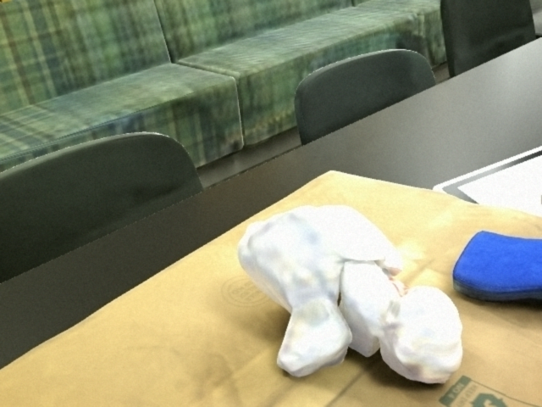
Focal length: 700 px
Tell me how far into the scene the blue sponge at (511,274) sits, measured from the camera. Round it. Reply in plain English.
About 49 cm from the camera.
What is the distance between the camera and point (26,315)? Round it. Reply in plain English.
Roughly 101 cm.
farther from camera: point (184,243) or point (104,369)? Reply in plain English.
Point (184,243) is further.
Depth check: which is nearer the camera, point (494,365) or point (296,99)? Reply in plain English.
Point (494,365) sits closer.
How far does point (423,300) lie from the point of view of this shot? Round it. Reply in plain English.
Estimated at 42 cm.
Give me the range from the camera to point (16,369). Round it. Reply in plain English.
That's 48 cm.
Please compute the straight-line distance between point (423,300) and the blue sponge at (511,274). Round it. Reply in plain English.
Around 11 cm.
